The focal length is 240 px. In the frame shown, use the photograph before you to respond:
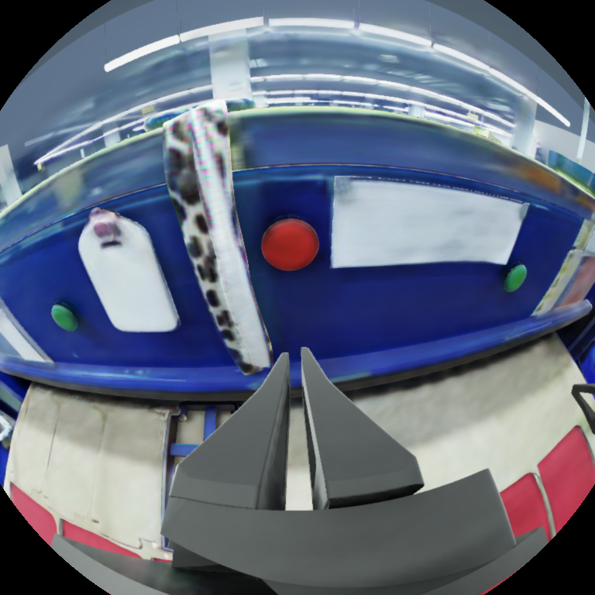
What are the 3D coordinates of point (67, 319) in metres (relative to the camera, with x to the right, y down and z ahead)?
(-0.229, 0.022, 0.164)

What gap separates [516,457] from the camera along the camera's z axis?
0.709 feet

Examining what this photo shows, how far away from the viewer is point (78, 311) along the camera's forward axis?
0.575 ft

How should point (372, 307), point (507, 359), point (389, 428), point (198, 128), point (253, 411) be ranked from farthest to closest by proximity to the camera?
point (507, 359) > point (389, 428) > point (372, 307) > point (198, 128) > point (253, 411)

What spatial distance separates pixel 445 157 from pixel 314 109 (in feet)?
0.280

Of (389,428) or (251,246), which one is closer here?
(251,246)

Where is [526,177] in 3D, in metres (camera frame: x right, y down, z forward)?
(0.185, -0.097, 0.115)

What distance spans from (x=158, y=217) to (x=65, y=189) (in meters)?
0.077

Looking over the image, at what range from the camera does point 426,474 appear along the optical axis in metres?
0.240

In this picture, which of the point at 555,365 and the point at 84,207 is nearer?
the point at 84,207

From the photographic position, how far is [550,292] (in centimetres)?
23.1

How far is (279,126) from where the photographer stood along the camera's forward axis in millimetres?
100

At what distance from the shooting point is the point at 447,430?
11.16 inches

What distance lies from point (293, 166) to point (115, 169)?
10.7 centimetres

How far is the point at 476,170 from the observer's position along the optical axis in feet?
0.384

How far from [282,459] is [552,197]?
302 millimetres

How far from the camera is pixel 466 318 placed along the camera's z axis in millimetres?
241
